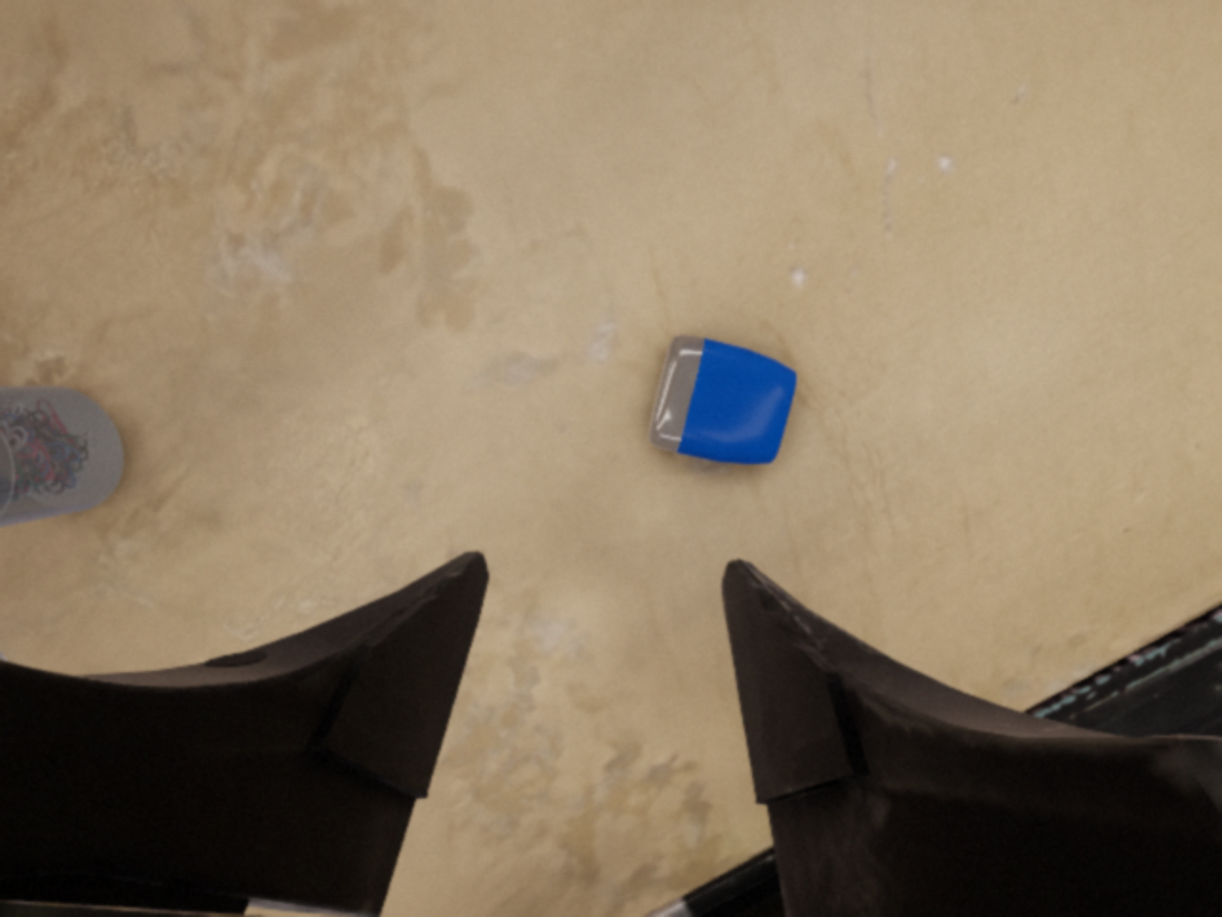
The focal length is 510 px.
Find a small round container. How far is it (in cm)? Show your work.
Pixel: (79, 453)
Edges: (62, 385), (62, 513)
Size in the image = 513 − 385 = 128 px
Physical size ≈ 5.5 cm
Depth = focal length × physical size / size in the image = 510 × 5.5 / 128 = 21.9 cm
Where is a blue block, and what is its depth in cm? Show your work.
Pixel: (732, 425)
Edges: (659, 387), (786, 419)
Size in the image = √((786 − 659)² + (419 − 387)²) = 131 px
Physical size ≈ 5.2 cm
Depth = focal length × physical size / size in the image = 510 × 5.2 / 131 = 20.2 cm
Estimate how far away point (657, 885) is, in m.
0.252
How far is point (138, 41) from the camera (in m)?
0.205
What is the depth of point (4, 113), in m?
0.210
